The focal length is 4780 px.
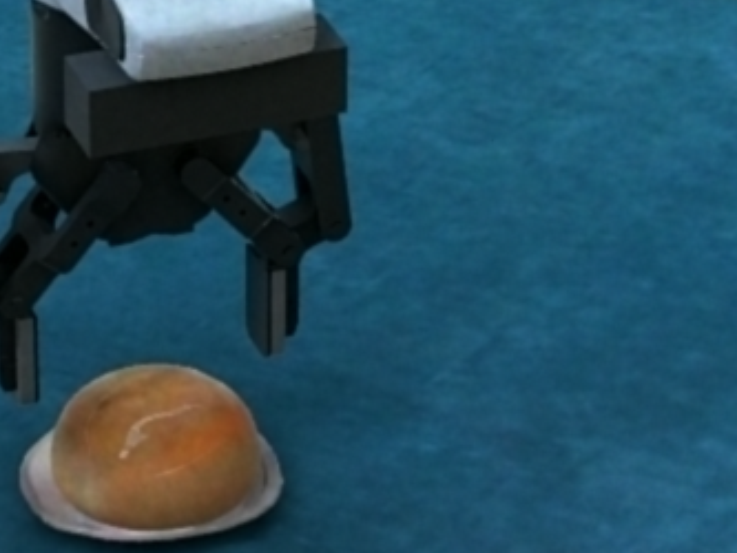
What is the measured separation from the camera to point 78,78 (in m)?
1.55

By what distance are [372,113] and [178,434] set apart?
0.31 m

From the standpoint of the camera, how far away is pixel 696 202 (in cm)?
191.5

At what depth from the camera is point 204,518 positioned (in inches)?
66.92

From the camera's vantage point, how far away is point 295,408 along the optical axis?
1781 mm

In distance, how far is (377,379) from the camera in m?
1.80

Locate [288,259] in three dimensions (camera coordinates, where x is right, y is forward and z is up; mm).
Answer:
(-28, 1688, 6)

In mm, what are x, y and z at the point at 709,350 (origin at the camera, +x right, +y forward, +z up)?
(130, 1820, -28)

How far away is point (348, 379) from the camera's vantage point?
70.80 inches

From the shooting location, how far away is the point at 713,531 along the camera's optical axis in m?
1.72

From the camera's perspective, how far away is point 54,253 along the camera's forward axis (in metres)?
1.65

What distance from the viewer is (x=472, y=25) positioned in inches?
80.22

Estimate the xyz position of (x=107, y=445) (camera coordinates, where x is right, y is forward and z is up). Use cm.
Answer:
(-9.2, 169.3, -6.0)
